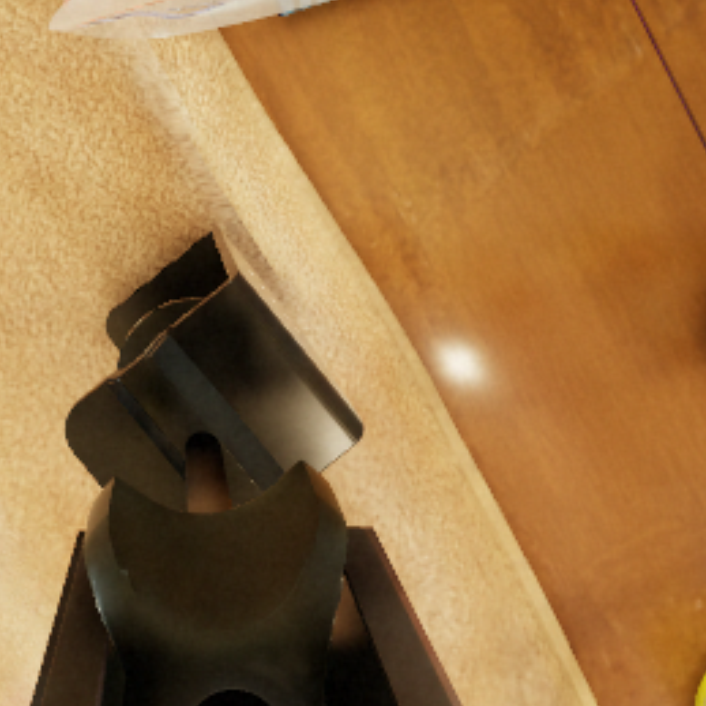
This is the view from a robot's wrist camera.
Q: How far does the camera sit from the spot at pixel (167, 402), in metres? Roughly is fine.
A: Estimated at 0.11 metres.
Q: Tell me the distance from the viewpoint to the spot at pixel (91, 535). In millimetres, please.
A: Around 71 millimetres.
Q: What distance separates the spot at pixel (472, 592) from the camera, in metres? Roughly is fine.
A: That's 0.27 metres.
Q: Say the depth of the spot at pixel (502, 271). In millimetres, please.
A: It's 234 millimetres away.
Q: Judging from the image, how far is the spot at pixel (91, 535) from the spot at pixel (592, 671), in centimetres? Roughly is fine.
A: ~29 centimetres
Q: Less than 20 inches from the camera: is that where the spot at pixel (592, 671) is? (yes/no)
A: yes
